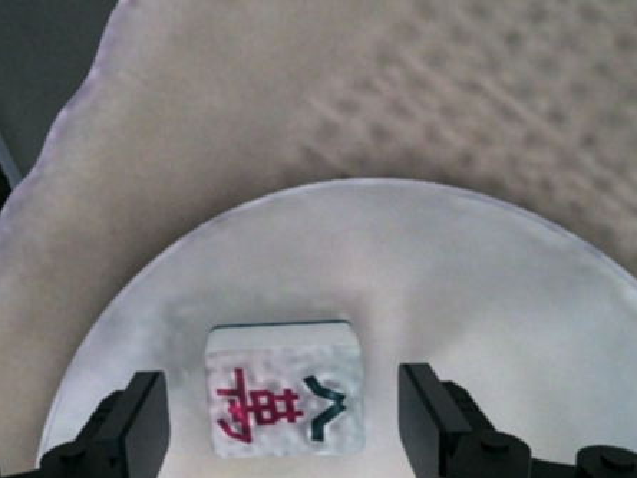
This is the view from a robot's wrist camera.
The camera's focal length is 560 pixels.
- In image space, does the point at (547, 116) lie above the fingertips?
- Yes.
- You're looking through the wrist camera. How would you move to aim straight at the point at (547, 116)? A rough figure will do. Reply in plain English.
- Lining up the fingers on the point at (547, 116) means moving them 3 inches to the right and 3 inches up.
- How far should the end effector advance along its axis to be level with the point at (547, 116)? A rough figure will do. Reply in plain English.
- The axial distance from the jaws to the point at (547, 116) is 1 inch.
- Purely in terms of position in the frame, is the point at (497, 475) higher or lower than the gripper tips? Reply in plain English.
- The point at (497, 475) is lower in the frame.
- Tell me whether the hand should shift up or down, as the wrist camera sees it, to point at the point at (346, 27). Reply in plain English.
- From the wrist cam's viewpoint, getting the tool on the point at (346, 27) means going up.
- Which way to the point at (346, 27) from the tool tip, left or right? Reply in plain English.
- The side of the gripper that the point at (346, 27) is on is the right.
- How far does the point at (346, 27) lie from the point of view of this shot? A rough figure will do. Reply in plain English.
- The point at (346, 27) lies at roughly 6 inches from the camera.
